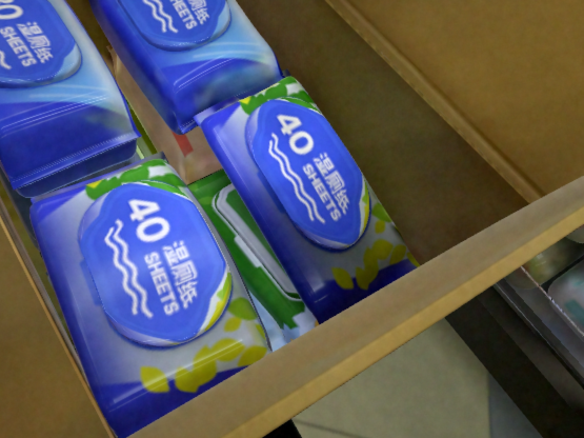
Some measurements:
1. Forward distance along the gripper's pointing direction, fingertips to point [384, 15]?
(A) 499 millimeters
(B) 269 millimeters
B
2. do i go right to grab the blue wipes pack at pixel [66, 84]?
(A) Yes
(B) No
B
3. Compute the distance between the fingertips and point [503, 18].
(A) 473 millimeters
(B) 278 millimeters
B
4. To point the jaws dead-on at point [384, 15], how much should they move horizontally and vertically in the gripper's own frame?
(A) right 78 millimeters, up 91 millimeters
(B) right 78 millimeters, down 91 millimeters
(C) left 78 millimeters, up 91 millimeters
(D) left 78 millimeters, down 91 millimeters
A
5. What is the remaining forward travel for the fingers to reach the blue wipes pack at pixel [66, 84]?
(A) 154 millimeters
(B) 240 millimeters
B
